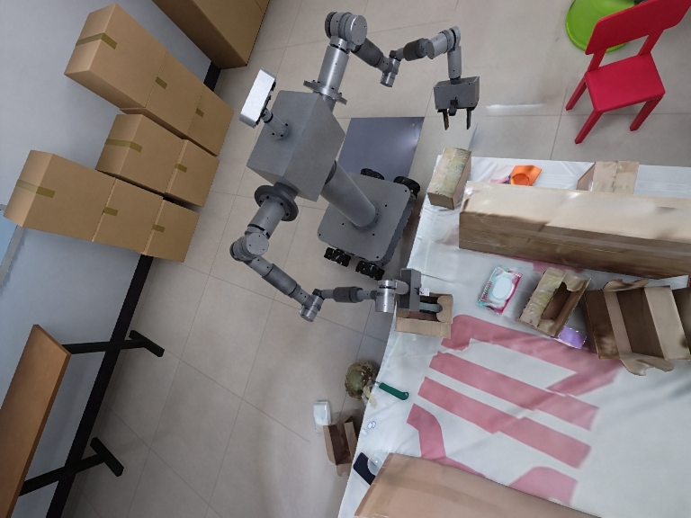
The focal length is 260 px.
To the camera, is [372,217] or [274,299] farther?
[274,299]

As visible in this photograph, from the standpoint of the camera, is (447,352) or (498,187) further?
(447,352)

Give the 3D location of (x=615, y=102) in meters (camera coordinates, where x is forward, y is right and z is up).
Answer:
(1.248, 1.273, 0.735)

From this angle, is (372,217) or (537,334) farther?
(372,217)

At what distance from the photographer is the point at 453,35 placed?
0.833 metres

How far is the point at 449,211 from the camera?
48.19 inches

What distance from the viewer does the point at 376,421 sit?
1173 mm

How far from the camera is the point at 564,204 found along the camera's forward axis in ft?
2.271

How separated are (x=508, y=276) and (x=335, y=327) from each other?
118.1cm

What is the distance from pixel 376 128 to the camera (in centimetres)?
205.4

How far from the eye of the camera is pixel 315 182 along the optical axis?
0.986 m

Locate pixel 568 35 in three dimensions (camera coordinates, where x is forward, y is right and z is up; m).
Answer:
(1.627, 1.367, 1.373)

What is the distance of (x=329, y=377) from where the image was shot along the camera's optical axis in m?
1.814

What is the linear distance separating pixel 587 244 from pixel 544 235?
10.7 centimetres

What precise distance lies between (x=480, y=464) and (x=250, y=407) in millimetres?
1638

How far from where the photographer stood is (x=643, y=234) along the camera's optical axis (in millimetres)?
619

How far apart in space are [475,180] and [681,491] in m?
1.204
